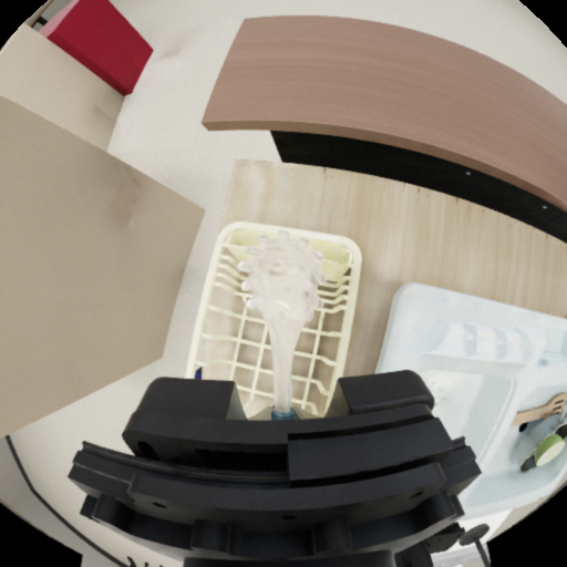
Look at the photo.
Question: How far is the fingertip position from the yellow dish rack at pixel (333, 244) (mm)? Digits only.
Answer: 141

